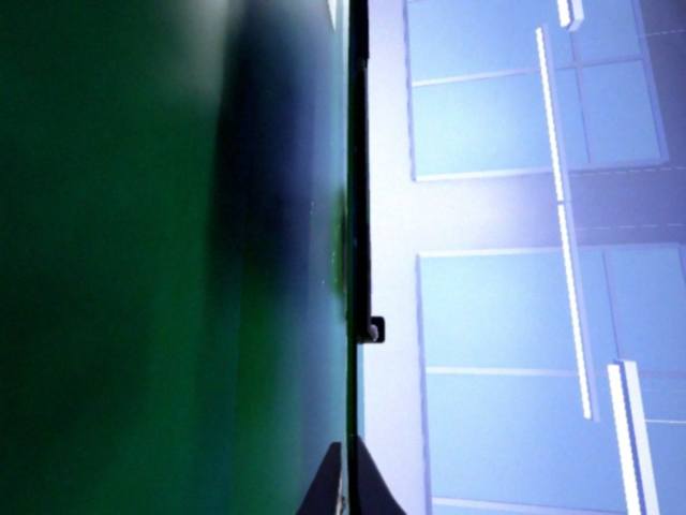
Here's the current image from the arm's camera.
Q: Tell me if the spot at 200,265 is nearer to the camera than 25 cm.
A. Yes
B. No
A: A. Yes
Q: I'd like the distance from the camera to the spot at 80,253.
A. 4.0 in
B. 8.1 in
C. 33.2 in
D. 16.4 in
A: A. 4.0 in
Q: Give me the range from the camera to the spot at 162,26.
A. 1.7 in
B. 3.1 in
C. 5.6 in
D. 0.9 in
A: C. 5.6 in
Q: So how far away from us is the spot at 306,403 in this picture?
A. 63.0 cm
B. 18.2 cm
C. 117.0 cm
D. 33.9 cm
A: D. 33.9 cm
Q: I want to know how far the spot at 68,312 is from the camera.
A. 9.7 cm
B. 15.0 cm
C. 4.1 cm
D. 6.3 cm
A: A. 9.7 cm
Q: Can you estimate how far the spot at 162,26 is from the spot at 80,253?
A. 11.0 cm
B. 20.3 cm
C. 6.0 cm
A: A. 11.0 cm
